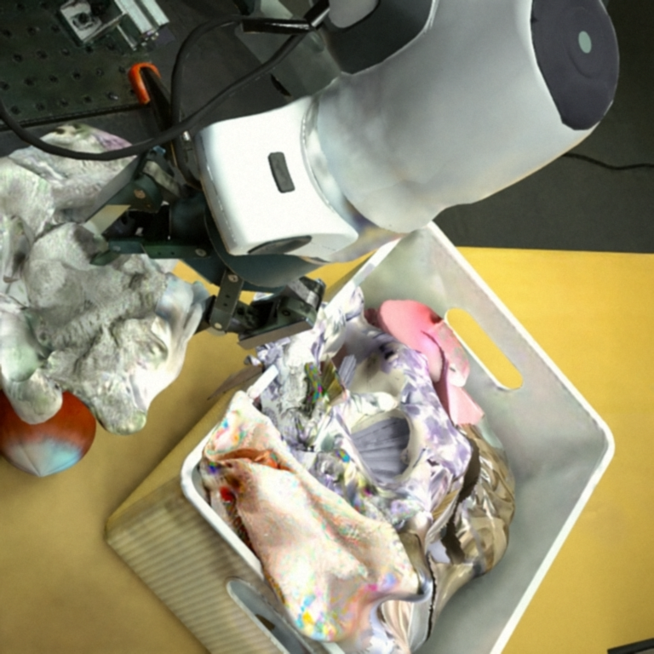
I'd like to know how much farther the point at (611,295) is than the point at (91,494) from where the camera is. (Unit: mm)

490 millimetres

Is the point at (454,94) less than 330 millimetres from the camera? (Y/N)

N

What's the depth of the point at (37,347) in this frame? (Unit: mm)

751 millimetres

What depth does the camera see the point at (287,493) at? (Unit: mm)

901 millimetres

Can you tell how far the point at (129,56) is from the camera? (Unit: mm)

1214 millimetres

